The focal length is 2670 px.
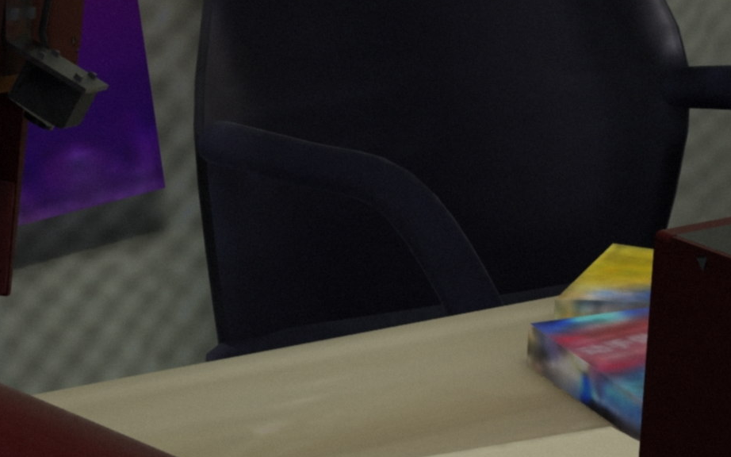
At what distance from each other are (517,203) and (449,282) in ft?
1.606

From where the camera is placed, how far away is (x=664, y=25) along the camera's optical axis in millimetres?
2580

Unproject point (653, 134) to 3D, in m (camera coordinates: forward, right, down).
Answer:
(2.579, 0.278, -0.091)

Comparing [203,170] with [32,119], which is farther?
[203,170]

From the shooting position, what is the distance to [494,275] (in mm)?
2582

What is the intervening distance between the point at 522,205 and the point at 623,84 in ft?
0.495

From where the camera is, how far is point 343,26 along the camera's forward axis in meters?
2.455

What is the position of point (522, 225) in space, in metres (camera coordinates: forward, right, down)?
(2.572, 0.152, -0.003)

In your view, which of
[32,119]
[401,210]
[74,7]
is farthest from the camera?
[401,210]

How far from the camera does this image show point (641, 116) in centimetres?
257.1

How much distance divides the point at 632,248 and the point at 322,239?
0.748 metres

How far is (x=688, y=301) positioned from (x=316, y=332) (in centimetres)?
167.3

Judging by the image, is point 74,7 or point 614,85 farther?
point 614,85

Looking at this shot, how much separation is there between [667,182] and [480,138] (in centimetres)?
20.3

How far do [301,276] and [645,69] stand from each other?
39.7cm

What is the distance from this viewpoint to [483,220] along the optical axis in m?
2.557

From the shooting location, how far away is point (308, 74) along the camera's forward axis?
2428 mm

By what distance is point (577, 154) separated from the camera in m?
2.565

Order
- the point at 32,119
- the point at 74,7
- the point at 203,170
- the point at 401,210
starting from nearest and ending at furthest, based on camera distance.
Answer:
the point at 32,119 → the point at 74,7 → the point at 401,210 → the point at 203,170

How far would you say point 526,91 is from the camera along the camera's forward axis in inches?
99.88

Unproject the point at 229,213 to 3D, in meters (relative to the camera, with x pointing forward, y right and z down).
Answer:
(2.395, -0.122, -0.013)

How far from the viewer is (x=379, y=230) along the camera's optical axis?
250.8 cm
